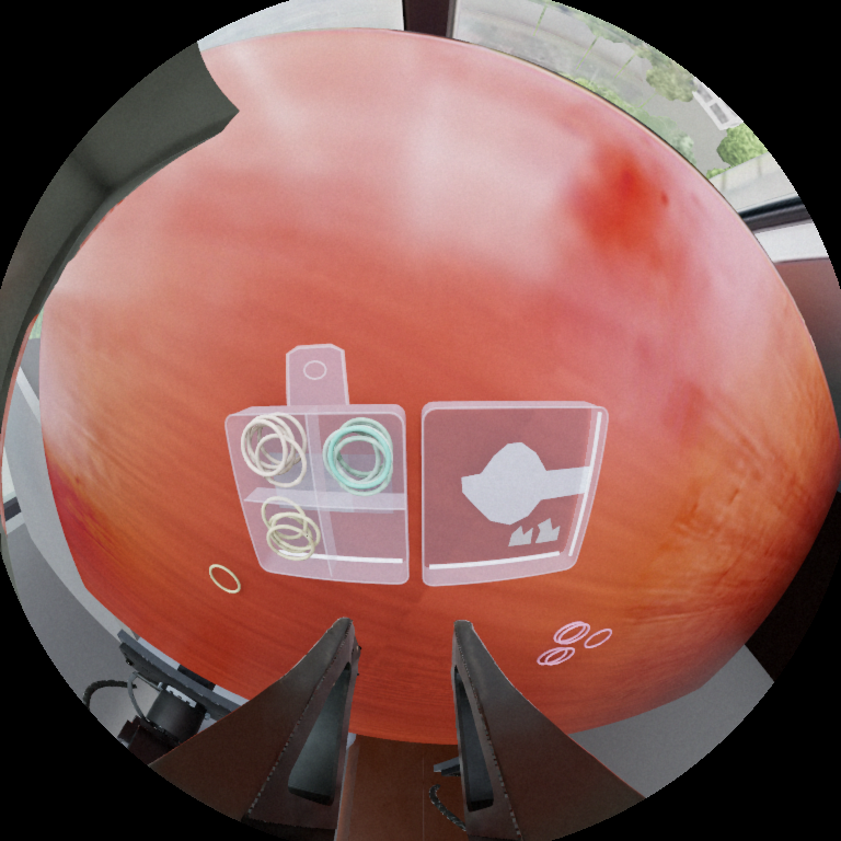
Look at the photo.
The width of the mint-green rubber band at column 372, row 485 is 2.0 cm.
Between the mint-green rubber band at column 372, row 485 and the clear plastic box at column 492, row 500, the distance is 4.5 cm.
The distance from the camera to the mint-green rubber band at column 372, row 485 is 9.3 cm.
